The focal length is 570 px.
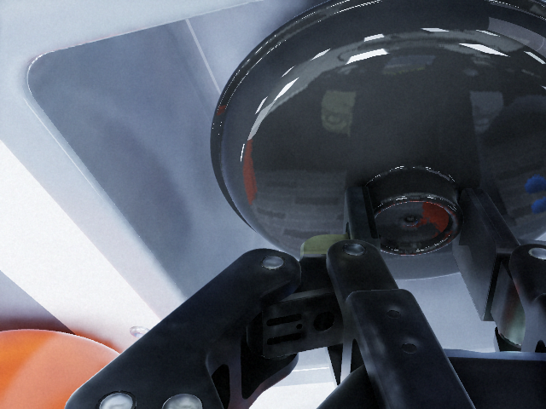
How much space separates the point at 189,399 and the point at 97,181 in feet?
0.247

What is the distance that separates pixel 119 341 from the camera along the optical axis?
8.50 inches

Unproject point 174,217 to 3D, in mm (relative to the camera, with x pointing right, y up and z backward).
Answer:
(-31, -4, -182)

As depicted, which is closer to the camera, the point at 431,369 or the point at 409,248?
the point at 431,369

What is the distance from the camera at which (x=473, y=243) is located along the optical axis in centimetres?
15.4

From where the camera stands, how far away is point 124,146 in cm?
15.6

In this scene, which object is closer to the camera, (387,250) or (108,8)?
(108,8)

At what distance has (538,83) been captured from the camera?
5.58 inches

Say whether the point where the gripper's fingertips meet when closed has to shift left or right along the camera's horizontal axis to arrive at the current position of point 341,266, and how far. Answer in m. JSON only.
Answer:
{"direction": "left", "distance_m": 0.026}

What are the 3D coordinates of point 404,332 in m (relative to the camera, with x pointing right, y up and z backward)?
(0.022, -0.021, -0.093)

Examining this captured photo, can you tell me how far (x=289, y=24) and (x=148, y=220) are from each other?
0.223 ft

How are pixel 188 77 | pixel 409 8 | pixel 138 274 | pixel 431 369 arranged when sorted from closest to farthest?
pixel 431 369, pixel 409 8, pixel 138 274, pixel 188 77

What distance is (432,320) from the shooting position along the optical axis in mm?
221

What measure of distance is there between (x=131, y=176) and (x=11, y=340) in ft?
0.262

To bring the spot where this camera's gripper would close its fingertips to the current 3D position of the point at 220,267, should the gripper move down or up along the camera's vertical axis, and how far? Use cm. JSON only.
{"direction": "down", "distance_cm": 2.0}

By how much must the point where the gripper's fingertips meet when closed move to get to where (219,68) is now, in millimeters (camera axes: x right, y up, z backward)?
(-60, 52, -33)

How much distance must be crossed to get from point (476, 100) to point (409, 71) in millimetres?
20

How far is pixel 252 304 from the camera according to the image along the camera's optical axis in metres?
0.111

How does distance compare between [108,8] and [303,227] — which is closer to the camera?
[108,8]

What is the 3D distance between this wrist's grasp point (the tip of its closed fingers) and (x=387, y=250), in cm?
1.2

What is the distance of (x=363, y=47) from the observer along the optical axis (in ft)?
0.457

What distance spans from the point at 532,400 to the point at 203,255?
0.428ft

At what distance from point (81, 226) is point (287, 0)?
0.096 metres

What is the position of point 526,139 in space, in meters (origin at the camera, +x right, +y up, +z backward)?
(0.068, 0.018, -0.154)

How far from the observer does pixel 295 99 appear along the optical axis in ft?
0.495

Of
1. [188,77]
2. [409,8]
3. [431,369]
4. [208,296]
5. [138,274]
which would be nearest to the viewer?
[431,369]

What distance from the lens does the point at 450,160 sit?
16.0 cm
